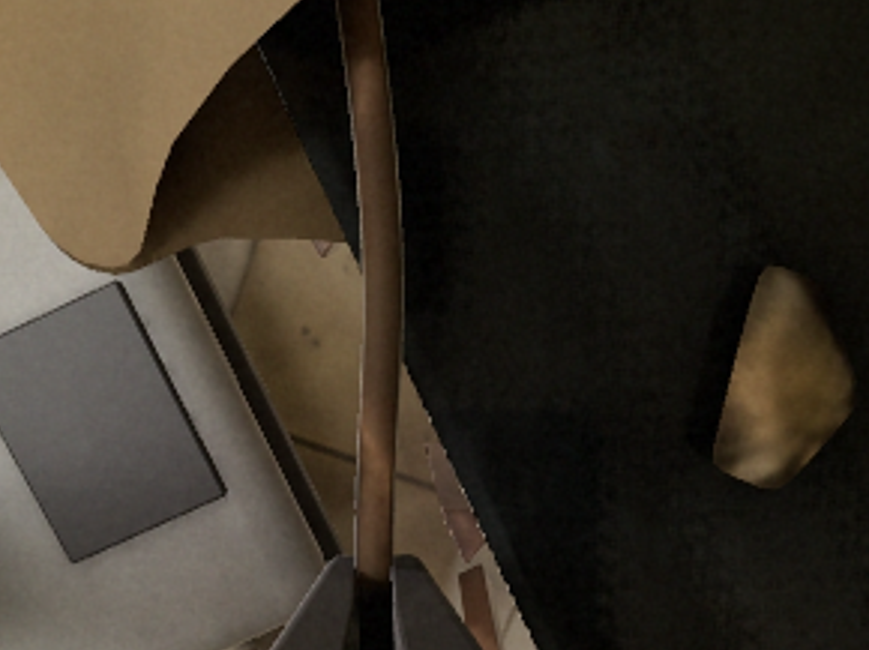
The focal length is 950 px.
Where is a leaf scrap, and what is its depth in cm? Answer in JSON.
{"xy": [783, 393], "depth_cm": 11.0}
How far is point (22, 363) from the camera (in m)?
0.778
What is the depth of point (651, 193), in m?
0.112
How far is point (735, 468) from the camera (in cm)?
11.3
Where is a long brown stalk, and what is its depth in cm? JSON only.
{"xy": [373, 387], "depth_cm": 10.2}
